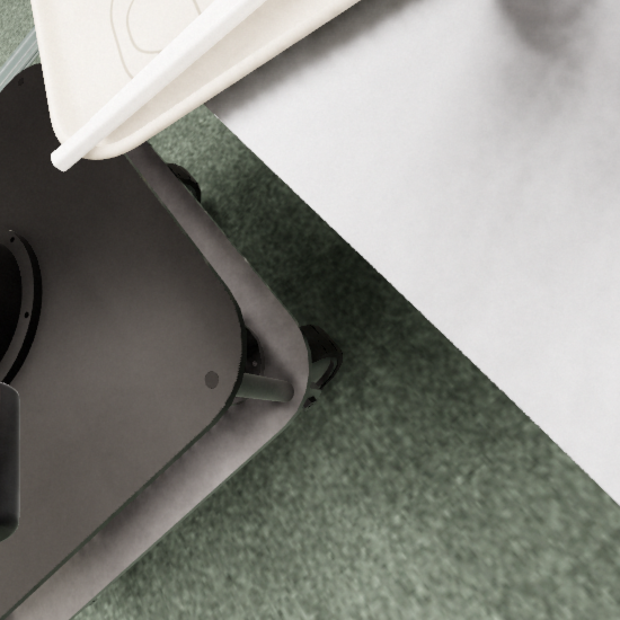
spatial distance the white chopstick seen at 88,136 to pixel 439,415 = 67 centimetres
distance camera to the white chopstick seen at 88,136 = 17 centimetres
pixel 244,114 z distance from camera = 18 centimetres
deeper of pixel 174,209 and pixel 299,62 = pixel 174,209
